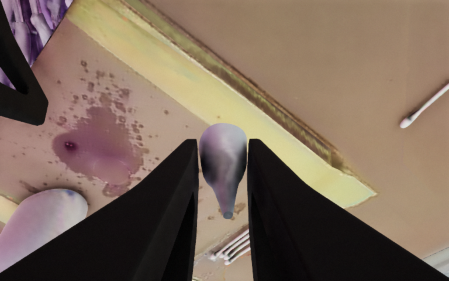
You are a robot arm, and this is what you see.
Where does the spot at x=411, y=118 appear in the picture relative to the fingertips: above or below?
Above.
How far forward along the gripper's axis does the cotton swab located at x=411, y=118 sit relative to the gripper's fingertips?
Approximately 8.4 centimeters.
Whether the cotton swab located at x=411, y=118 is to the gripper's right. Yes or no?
yes
